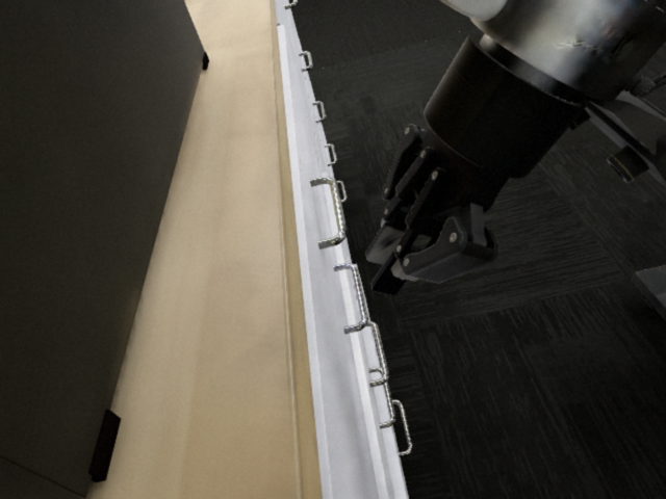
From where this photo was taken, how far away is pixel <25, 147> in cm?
17.7 centimeters.
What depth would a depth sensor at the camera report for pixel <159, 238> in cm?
28.4 centimeters.
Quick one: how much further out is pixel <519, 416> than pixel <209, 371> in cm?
79.8 centimeters.
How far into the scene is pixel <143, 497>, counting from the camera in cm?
17.0 centimeters.
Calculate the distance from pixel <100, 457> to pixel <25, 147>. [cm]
12.9 centimeters.
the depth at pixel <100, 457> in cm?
17.7 centimeters.
